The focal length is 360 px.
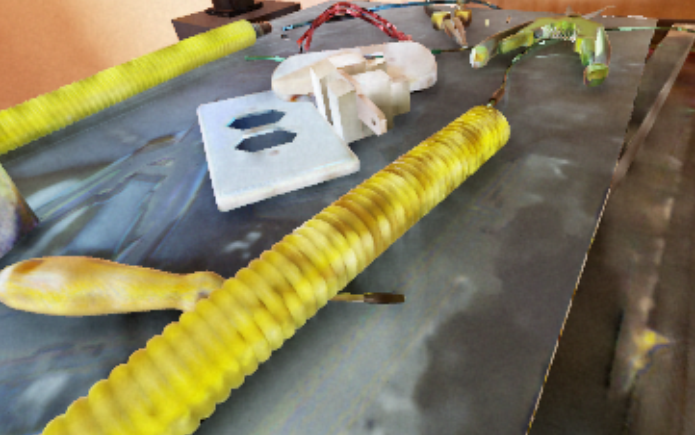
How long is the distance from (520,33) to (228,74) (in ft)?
0.811

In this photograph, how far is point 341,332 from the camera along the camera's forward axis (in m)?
0.124

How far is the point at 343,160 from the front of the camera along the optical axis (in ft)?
0.604

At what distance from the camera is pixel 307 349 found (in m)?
0.121

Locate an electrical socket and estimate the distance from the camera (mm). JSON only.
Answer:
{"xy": [347, 97], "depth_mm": 191}

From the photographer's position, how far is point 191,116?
0.867 ft

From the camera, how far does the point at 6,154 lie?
9.99 inches

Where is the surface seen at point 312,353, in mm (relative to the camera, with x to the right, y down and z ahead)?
(-10, 42, 120)

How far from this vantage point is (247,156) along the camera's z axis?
19.2cm

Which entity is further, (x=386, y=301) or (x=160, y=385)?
(x=386, y=301)

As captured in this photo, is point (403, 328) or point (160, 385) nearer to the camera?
point (160, 385)

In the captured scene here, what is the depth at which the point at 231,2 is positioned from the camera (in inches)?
19.43

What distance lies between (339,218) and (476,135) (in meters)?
0.079

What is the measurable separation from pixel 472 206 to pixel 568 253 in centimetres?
4.1

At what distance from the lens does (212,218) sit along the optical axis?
0.576 feet

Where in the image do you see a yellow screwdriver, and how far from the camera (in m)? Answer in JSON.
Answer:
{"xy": [43, 283], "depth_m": 0.130}

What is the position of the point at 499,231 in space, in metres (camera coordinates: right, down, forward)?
(0.062, 0.005, 0.146)

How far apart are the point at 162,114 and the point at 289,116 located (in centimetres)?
11.4

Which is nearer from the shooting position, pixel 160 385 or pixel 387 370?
pixel 160 385
